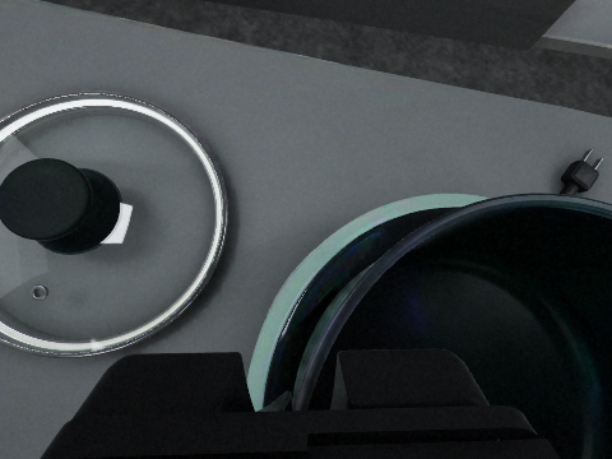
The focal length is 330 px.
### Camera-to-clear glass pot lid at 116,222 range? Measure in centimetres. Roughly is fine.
~23 cm

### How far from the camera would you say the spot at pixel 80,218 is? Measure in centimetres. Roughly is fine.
~20 cm

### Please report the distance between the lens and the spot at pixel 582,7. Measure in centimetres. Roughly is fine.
~109 cm

